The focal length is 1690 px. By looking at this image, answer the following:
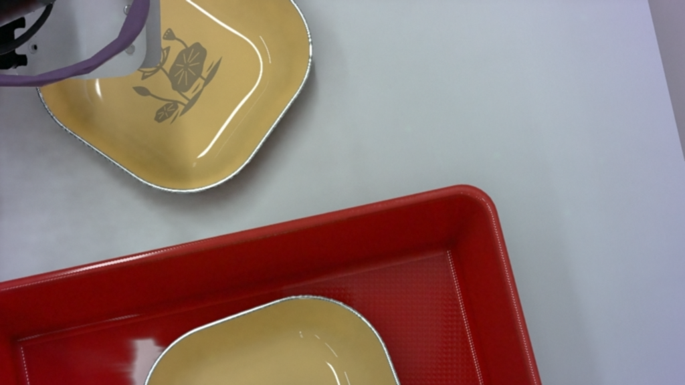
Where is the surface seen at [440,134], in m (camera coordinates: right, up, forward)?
(0.059, 0.035, 1.019)

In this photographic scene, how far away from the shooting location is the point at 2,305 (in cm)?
91.7

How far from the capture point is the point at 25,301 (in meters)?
0.92

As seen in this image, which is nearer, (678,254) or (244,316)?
(244,316)

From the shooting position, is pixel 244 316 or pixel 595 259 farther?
pixel 595 259

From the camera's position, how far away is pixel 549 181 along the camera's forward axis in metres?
1.02

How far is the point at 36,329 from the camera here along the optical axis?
0.96 metres

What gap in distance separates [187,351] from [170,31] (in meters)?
0.20

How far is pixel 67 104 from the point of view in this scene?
1.00m

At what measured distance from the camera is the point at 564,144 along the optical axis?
1.02 m

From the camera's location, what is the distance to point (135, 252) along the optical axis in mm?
988

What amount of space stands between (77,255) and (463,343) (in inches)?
9.07

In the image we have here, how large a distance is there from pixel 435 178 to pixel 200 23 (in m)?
0.17

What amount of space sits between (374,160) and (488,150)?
0.227ft

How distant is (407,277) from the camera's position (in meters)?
0.99

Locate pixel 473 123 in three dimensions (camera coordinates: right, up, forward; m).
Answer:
(0.079, 0.042, 1.022)

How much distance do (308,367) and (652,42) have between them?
29.4 cm

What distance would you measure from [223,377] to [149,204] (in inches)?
4.42

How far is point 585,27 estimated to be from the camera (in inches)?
40.99

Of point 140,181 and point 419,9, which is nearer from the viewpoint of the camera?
point 140,181

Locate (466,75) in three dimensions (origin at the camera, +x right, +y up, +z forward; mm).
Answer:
(75, 71, 1028)
